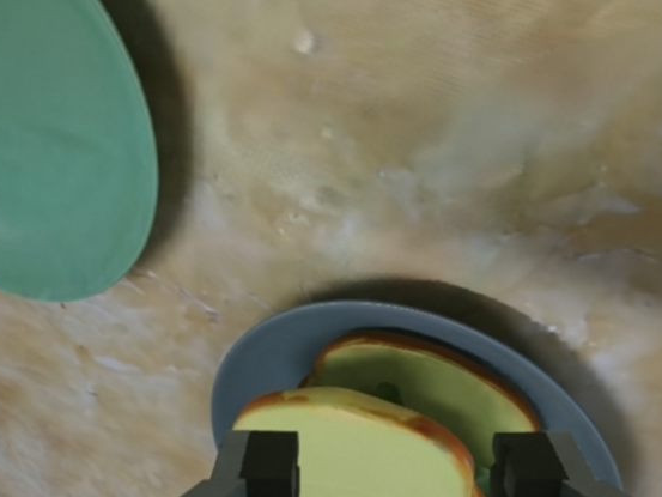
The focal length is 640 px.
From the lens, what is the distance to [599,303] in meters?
0.221

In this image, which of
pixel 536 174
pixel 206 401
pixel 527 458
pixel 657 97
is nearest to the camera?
pixel 527 458

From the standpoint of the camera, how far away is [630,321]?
0.219 meters

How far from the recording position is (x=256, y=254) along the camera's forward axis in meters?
0.269

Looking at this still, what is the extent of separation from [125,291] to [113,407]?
8.7cm

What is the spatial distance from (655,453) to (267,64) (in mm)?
204

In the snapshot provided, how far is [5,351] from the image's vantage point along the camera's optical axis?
0.373m

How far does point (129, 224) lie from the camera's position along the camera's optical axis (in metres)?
0.270

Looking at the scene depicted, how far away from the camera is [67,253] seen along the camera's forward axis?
29.9 centimetres

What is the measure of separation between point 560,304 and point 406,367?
0.197 ft

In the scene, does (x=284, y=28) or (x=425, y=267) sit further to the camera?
(x=425, y=267)

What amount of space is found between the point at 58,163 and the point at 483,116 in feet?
0.604

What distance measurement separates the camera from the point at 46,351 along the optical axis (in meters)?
0.358

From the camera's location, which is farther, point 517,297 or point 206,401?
point 206,401

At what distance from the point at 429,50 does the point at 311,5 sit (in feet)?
0.137

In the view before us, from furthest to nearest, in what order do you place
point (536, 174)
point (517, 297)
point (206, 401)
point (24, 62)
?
point (206, 401) → point (24, 62) → point (517, 297) → point (536, 174)

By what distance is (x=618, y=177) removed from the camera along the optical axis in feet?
0.652

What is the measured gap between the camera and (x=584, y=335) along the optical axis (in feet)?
0.750

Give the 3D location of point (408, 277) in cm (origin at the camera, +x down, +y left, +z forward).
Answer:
(1.1, -3.0, 24.5)

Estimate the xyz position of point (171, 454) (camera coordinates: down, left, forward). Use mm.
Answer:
(115, 88, 359)

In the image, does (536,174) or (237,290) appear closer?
(536,174)

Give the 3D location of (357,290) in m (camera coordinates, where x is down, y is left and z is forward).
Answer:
(0.017, -0.011, 0.258)

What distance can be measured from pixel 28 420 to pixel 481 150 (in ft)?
1.091
